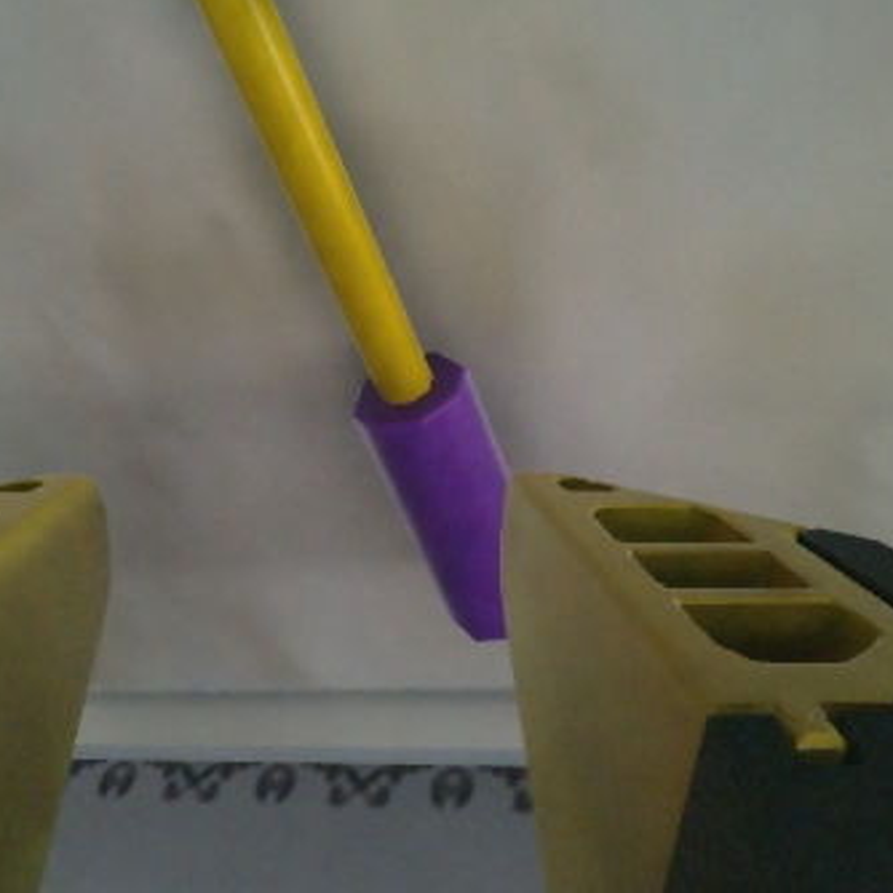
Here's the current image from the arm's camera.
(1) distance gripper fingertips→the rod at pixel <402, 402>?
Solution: 45 millimeters.
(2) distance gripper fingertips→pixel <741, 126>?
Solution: 75 millimeters.
